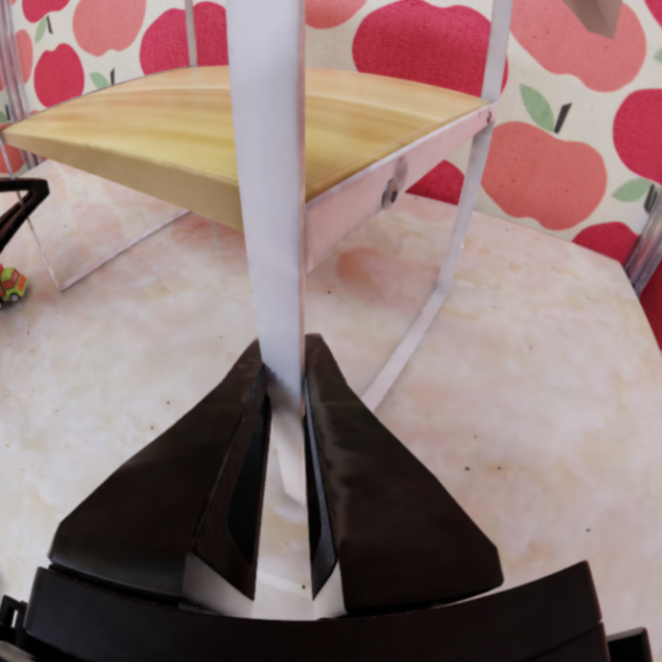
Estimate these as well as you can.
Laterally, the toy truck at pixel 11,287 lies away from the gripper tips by 283 mm to the left.
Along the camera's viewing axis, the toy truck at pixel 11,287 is 255 mm out.
